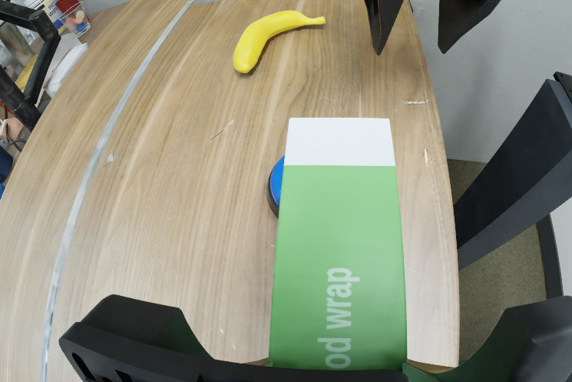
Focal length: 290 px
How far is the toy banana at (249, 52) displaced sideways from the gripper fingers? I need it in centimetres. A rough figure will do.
12cm to the left, approximately.

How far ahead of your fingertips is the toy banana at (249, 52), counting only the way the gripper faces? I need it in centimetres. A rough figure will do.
29cm along the approach axis.

